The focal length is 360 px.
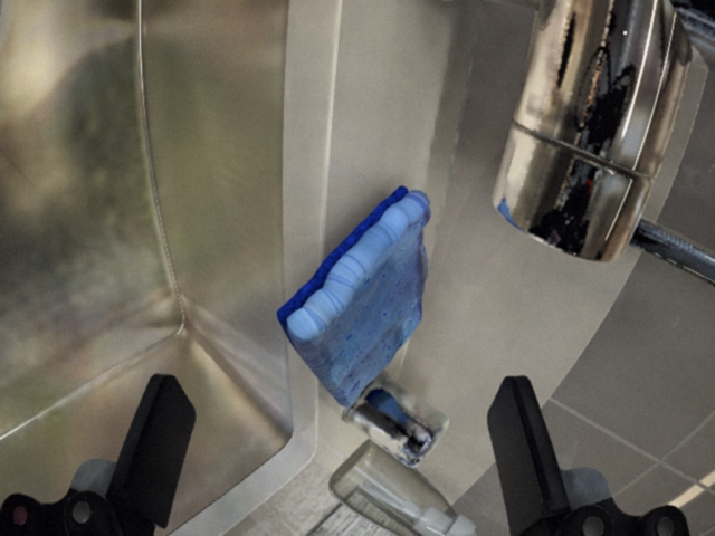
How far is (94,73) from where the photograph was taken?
150mm

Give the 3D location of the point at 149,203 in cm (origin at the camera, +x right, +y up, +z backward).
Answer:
(-14.5, 4.5, -22.1)

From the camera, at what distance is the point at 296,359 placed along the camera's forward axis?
16.8 centimetres

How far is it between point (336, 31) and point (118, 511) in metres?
0.125

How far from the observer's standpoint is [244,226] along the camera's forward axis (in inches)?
6.17

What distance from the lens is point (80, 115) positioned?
15.6 cm

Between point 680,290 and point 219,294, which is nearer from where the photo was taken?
point 680,290

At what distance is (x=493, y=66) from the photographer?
0.446 feet

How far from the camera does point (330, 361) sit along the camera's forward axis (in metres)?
0.134

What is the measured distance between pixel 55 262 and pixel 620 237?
28.6 cm

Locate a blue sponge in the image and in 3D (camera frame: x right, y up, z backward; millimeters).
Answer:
(373,307), at (6, -16, -142)

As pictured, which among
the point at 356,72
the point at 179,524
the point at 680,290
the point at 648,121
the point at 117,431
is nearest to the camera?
the point at 648,121

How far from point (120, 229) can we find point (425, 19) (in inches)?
8.79

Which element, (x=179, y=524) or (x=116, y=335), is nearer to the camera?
(x=179, y=524)

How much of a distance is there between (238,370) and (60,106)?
0.215 meters

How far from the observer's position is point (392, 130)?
0.121 m

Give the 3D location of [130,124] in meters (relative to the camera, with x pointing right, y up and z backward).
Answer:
(-0.142, 0.090, -0.184)

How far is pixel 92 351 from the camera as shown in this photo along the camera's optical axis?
225mm
